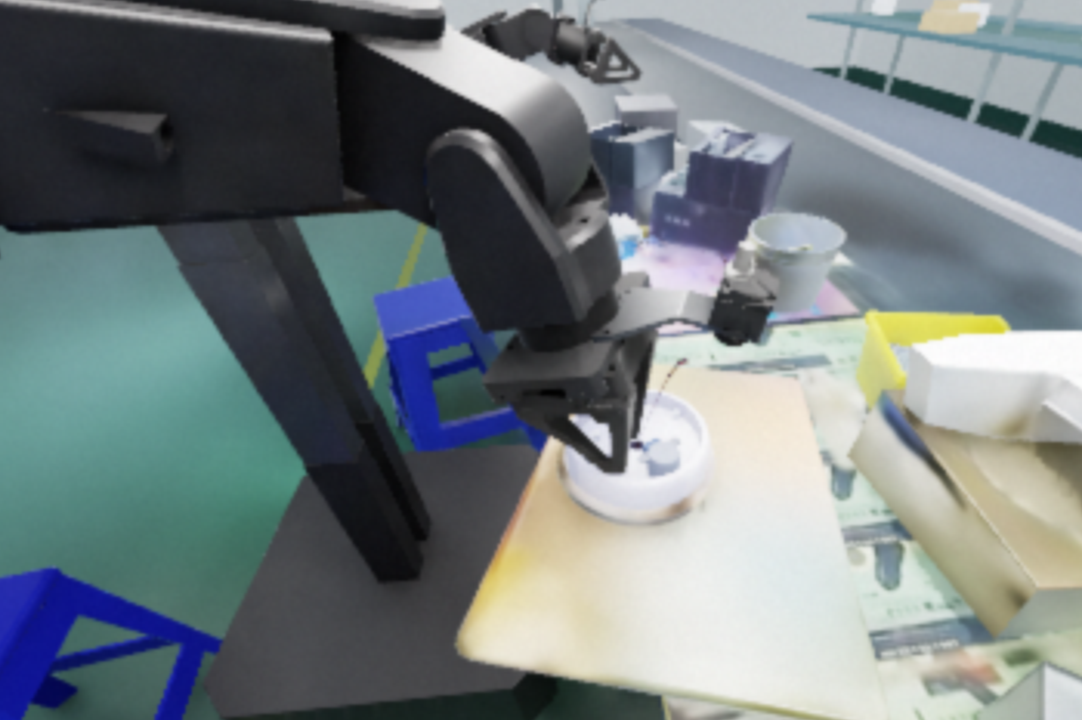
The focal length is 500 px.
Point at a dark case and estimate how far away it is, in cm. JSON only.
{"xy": [715, 180], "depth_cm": 77.2}
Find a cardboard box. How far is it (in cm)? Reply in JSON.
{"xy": [962, 505], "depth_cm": 36.1}
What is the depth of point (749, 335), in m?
0.230
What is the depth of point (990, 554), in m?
0.338
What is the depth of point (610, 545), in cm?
33.7
